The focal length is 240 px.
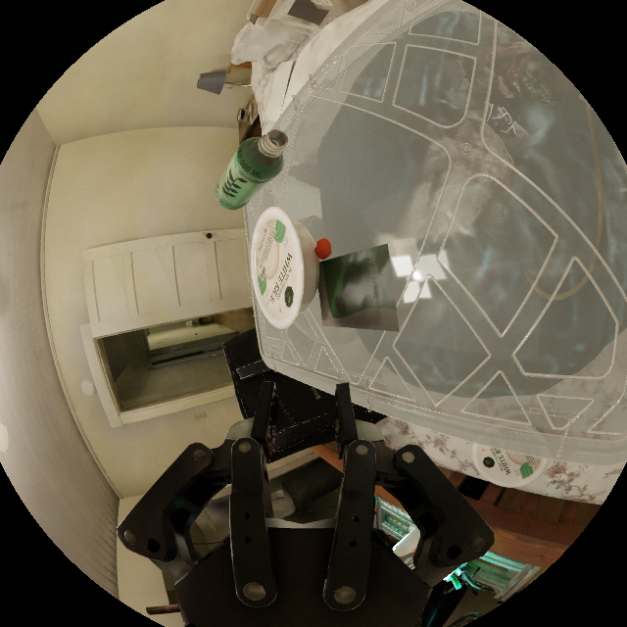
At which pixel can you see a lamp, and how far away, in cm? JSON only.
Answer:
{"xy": [210, 80], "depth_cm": 91.5}

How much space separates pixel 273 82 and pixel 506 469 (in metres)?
1.42

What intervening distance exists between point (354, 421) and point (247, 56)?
3.893ft

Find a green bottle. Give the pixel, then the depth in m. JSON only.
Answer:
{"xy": [233, 184], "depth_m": 0.287}

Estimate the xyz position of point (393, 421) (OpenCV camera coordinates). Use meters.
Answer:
(0.199, 0.269, 0.530)

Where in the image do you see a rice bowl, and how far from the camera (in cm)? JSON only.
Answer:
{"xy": [289, 265], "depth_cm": 23.5}

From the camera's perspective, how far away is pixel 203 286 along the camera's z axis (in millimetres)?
1827

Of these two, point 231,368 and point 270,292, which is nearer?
point 270,292

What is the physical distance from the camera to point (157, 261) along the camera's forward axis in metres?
1.60

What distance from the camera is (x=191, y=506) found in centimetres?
6.7

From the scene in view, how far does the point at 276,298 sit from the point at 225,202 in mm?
209

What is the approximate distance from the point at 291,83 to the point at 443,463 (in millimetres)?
905

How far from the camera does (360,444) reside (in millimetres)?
86

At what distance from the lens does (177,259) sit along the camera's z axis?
1.69 metres

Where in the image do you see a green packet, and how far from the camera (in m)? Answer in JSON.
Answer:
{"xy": [365, 282], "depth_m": 0.186}

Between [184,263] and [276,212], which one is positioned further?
[184,263]

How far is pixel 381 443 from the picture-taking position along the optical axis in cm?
9.1

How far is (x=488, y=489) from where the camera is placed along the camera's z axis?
31.5cm

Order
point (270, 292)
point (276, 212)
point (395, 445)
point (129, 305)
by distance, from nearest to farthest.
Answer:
point (276, 212) → point (270, 292) → point (395, 445) → point (129, 305)

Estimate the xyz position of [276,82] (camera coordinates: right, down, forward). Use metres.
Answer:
(-0.156, -0.980, 0.669)

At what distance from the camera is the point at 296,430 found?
0.41 m
